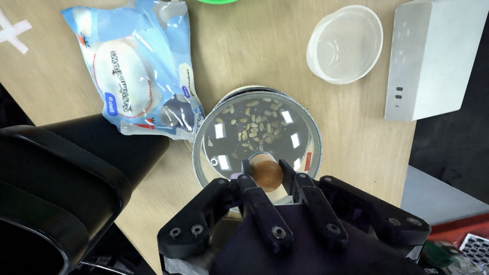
**What's the distance between the gripper's fingertips and the translucent plastic cup located at (349, 37)? Round it. Answer in a sentence.**
The fingertips are 0.24 meters from the translucent plastic cup located at (349, 37).

**What's the distance between the gripper's fingertips and the black stacked bins located at (124, 158)? Round it. Answer in a sentence.**
The fingertips are 0.16 meters from the black stacked bins located at (124, 158).

**What's the distance between the gripper's fingertips and the white rectangular box located at (435, 29)? Round it. Answer in a sentence.**
The fingertips are 0.30 meters from the white rectangular box located at (435, 29).

**What's the distance between the gripper's fingertips and the blue marshmallow bag located at (119, 64)? Round it. Answer in a sentence.**
The fingertips are 0.22 meters from the blue marshmallow bag located at (119, 64).

